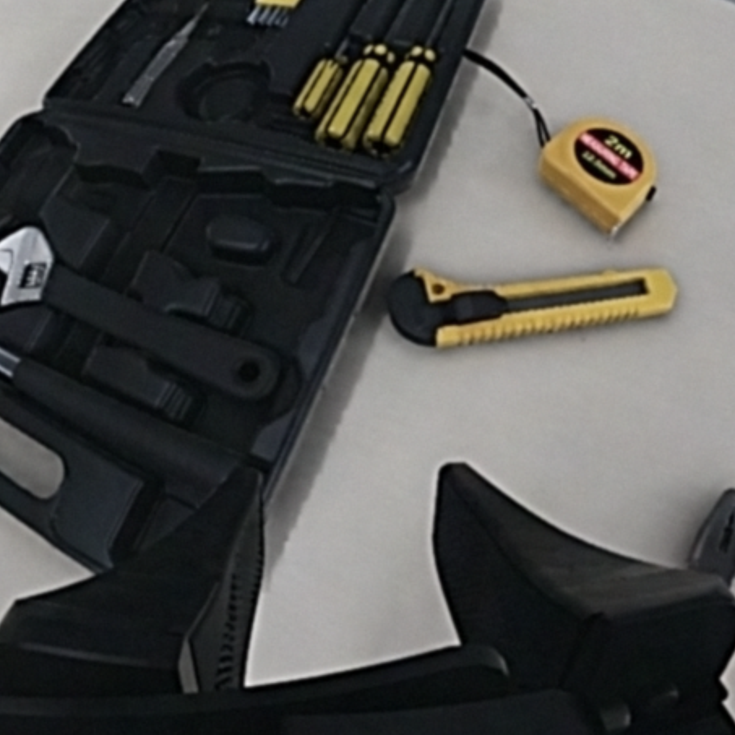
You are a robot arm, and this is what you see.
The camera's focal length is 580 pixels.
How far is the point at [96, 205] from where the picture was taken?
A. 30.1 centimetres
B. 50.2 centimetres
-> A.
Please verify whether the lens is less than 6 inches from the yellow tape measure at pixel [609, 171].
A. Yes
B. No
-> B.
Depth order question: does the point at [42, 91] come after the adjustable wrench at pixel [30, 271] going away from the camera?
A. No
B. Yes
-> B.
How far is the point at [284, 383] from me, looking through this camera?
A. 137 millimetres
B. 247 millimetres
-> B.
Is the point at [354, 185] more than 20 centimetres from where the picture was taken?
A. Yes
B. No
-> A.
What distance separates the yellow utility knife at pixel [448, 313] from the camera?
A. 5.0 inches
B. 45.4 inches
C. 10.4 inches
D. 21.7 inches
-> C.
